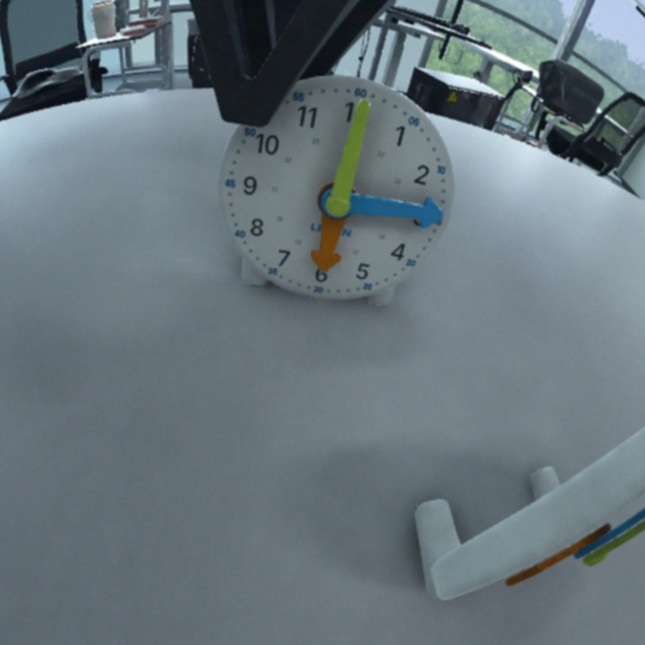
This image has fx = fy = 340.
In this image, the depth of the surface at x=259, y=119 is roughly 8.8 cm.
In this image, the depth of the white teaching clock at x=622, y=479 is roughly 4.0 cm.
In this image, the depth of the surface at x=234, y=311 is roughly 14.0 cm.
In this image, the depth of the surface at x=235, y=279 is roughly 15.0 cm.
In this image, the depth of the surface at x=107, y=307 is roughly 13.0 cm.
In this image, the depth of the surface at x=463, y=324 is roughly 15.8 cm.
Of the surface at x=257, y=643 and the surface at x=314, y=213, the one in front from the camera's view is the surface at x=257, y=643.
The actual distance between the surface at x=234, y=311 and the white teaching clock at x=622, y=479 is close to 13.9 cm.
